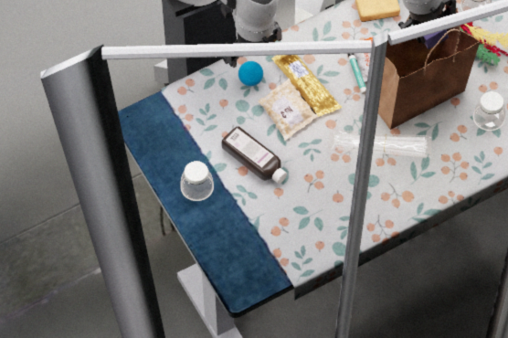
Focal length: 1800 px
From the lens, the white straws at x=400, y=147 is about 14 feet away.
